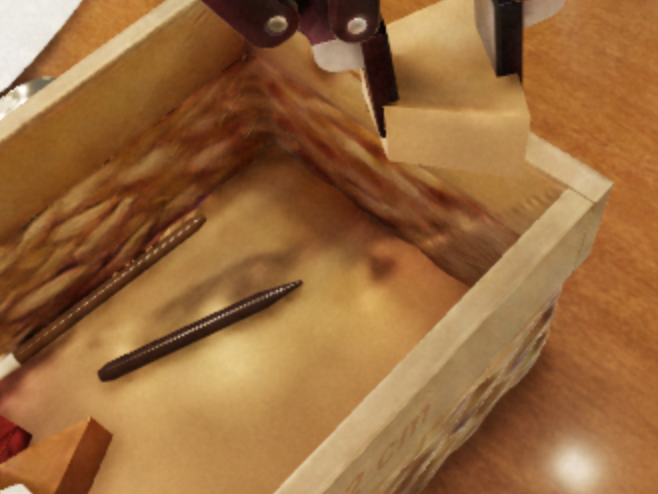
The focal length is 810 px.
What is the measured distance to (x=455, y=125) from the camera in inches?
8.40

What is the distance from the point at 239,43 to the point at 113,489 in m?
0.204

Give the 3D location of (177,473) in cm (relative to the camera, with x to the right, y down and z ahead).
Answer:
(-6.4, 9.5, 35.0)

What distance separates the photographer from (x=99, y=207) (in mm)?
367

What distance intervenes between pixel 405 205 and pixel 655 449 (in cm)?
14.4

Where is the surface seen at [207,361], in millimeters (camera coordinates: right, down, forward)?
(-56, 51, 375)

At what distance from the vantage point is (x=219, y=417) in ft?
1.182

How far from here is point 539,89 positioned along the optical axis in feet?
1.453

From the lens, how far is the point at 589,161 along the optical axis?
41.6 centimetres

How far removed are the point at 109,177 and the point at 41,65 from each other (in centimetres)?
17.7

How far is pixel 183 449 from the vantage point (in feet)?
1.165

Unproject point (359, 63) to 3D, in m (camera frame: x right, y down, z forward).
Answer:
(0.008, -0.047, 0.206)

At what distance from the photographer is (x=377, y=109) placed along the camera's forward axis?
0.709 ft

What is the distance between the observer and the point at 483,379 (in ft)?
0.986

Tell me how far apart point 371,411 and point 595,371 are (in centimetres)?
16.0

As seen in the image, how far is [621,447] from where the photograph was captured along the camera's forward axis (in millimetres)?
343
